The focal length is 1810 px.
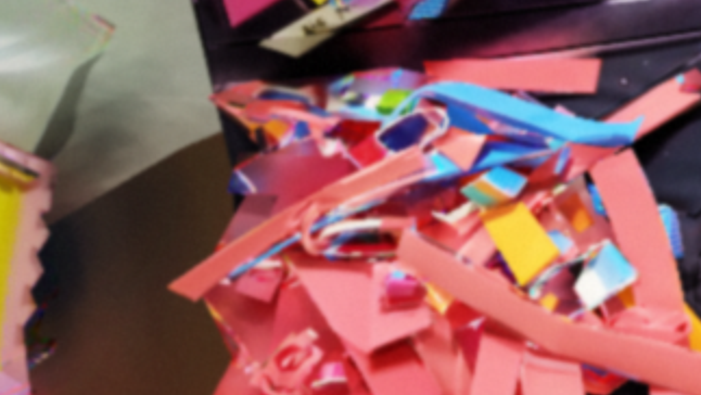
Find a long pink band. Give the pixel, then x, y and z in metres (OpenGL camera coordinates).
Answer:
(678, 367), at (0.169, -0.088, -0.932)

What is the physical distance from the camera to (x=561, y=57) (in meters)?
1.057

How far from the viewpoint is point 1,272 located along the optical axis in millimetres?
1445

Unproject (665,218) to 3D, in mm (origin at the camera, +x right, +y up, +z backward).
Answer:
(171, -11, -980)

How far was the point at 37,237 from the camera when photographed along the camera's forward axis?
1454 millimetres

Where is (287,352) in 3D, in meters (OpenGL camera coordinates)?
(-0.035, -0.088, -1.035)

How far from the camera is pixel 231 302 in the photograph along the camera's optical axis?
1.096 m

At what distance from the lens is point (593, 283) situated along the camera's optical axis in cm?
97.1

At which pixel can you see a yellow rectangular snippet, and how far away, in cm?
[515, 222], 99.6 cm

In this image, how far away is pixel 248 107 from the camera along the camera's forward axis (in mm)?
1132

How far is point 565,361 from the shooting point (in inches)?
38.00

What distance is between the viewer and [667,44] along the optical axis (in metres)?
1.027

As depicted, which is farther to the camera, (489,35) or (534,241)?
(489,35)

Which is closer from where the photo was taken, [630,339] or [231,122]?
[630,339]

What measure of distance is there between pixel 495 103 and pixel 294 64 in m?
0.174

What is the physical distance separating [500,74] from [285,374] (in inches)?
8.48

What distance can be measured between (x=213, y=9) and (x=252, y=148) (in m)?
0.112

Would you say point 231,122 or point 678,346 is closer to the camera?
point 678,346

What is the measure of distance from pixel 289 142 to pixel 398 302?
156 millimetres
